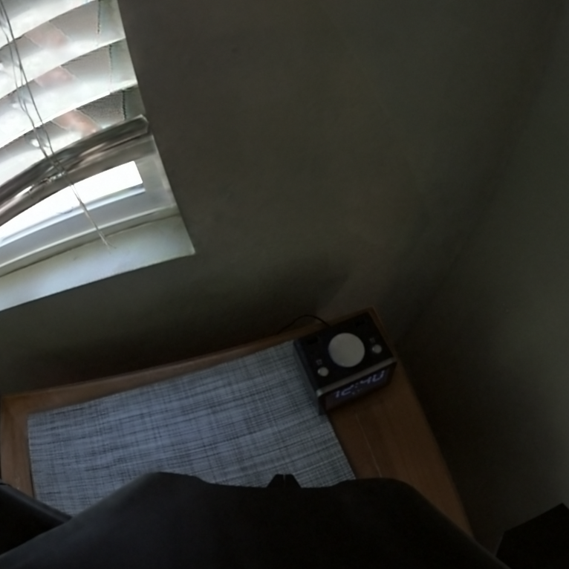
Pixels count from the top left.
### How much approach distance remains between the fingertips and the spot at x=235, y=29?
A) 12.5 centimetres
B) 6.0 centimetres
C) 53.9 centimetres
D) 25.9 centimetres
B) 6.0 centimetres

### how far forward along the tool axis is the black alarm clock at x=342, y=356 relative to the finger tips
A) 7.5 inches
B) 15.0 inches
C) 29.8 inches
A) 7.5 inches

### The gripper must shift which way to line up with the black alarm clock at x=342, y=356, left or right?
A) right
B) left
A) right

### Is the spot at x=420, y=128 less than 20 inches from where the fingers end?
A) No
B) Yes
B) Yes

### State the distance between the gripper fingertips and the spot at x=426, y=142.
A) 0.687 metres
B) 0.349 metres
B) 0.349 metres

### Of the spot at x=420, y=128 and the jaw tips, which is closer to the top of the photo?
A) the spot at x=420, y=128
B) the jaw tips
A) the spot at x=420, y=128

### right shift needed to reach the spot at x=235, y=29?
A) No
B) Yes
A) No

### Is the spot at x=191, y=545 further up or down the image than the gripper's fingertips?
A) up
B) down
B) down

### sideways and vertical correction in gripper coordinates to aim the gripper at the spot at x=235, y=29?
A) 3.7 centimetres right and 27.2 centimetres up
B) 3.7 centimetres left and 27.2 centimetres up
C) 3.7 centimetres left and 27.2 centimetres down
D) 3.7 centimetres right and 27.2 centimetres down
B) 3.7 centimetres left and 27.2 centimetres up

